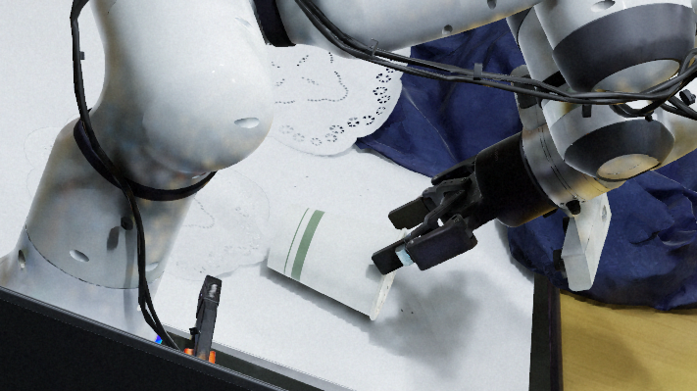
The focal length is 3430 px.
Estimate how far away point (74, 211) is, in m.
2.482
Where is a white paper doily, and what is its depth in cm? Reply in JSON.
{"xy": [222, 204], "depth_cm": 320.8}
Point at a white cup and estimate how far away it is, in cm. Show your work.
Position in the image: (303, 238)
Edge pixels: (322, 292), (347, 216)
Size in pixels = √((347 - 322)² + (292 - 216)²) = 80 px
Actual size ≈ 7.3 cm
Distance = focal length · actual size / size in pixels = 3430 · 7.3 / 80 = 313.0 cm
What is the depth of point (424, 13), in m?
2.410
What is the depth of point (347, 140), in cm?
335.4
